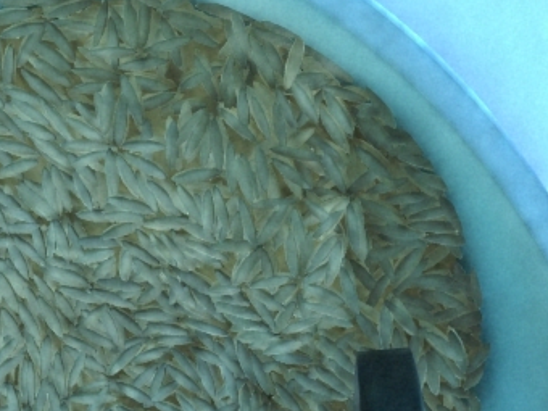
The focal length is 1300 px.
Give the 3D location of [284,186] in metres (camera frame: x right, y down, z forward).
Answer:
(0.002, -0.003, 0.192)

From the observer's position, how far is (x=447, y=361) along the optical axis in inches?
7.67

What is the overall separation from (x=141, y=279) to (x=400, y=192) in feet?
0.14

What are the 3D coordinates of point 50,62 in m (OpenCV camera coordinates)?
(-0.033, -0.021, 0.193)

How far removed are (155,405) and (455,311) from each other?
0.170 ft

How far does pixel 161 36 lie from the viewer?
190 millimetres

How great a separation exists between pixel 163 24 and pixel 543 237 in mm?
78

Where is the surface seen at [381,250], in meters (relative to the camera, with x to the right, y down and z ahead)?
(0.016, 0.007, 0.192)

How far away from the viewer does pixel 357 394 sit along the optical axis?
157 mm

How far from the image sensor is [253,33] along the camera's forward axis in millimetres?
188

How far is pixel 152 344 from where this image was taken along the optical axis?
0.21 metres

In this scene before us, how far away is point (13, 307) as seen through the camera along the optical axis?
21.1 centimetres

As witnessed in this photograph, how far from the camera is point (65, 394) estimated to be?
0.21 metres

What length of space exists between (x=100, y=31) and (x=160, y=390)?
0.06 metres

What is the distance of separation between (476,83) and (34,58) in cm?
6.8

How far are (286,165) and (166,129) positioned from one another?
0.02 m

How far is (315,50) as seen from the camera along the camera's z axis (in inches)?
7.33

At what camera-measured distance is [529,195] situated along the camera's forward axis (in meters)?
0.13
